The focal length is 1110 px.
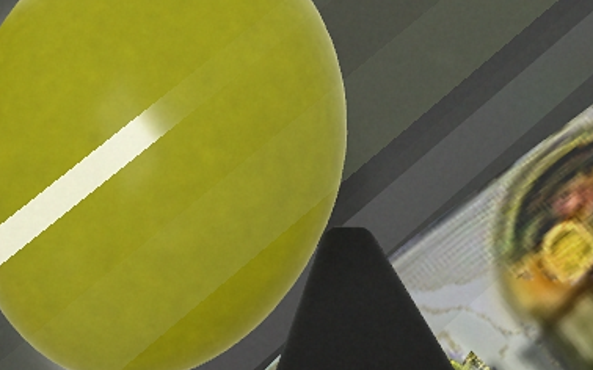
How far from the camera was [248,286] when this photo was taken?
5.72 inches

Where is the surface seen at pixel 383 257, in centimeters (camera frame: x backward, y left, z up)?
(-10.9, -0.9, -0.7)

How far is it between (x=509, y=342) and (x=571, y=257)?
0.72 inches

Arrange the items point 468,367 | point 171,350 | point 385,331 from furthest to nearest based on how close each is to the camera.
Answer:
1. point 468,367
2. point 171,350
3. point 385,331

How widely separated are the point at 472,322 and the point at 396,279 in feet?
0.280

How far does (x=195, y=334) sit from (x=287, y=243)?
0.67 inches

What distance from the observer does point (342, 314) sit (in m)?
0.097

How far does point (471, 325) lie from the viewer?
18.6cm

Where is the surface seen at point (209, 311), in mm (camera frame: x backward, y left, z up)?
(-143, 11, -16)

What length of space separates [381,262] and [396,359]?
0.019 m

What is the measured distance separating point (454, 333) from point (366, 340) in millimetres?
96

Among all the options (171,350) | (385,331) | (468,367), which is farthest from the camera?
(468,367)

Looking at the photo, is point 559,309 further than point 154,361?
Yes

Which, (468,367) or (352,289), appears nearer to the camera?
(352,289)

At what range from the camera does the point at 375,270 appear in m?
0.105

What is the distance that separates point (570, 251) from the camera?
18.9cm

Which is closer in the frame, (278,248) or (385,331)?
(385,331)

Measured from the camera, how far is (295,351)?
0.298ft

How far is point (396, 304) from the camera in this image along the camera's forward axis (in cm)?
9.9

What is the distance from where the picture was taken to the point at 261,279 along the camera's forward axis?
0.147 meters

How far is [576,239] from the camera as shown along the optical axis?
0.190 m

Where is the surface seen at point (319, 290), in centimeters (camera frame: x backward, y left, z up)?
(-10.1, -0.2, -1.0)
